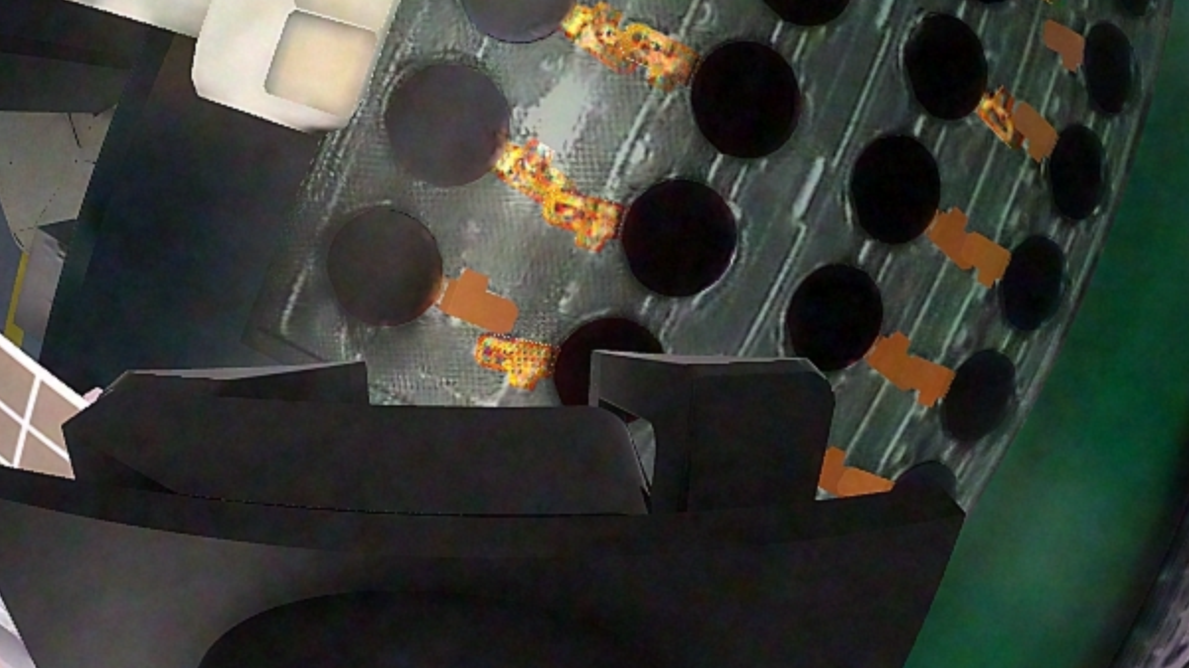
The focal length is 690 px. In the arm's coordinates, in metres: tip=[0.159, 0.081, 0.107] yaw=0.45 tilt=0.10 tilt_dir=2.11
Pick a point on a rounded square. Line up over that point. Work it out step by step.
Rounded square: pixel (303, 66)
Going straight down, the gripper lands at: (490, 304)
Gap right in the image ≈ -0.056 m
Gap up in the image ≈ 0.079 m
Image right, in the arm's axes = (cos(yaw), sin(yaw)) = (cos(0.45), sin(0.45)) = (0.900, 0.435)
Image up, in the arm's axes = (-sin(yaw), cos(yaw)) = (-0.435, 0.900)
Move = gap right × image right + gap up × image up = -0.056 × (0.900, 0.435) + 0.079 × (-0.435, 0.900) = (-0.085, 0.047) m
Goal = tip + move = (0.159, 0.081) + (-0.085, 0.047) = (0.074, 0.128) m
Distance to move = √((-0.085)² + 0.047²) = 0.097 m
Lined up before the move (within 0.02 m)? 0.097 ≥ 0.02, so no
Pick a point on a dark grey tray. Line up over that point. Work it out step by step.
Dark grey tray: pixel (540, 78)
Going straight down, the gripper lands at: (490, 304)
Gap right in the image ≈ 0.017 m
Gap up in the image ≈ 0.077 m
Image right, in the arm's axes = (cos(yaw), sin(yaw)) = (cos(0.45), sin(0.45)) = (0.900, 0.435)
Image up, in the arm's axes = (-sin(yaw), cos(yaw)) = (-0.435, 0.900)
Move = gap right × image right + gap up × image up = 0.017 × (0.900, 0.435) + 0.077 × (-0.435, 0.900) = (-0.018, 0.077) m
Goal = tip + move = (0.159, 0.081) + (-0.018, 0.077) = (0.141, 0.158) m
Distance to move = √((-0.018)² + 0.077²) = 0.079 m
Lined up before the move (within 0.02 m)? 0.079 ≥ 0.02, so no
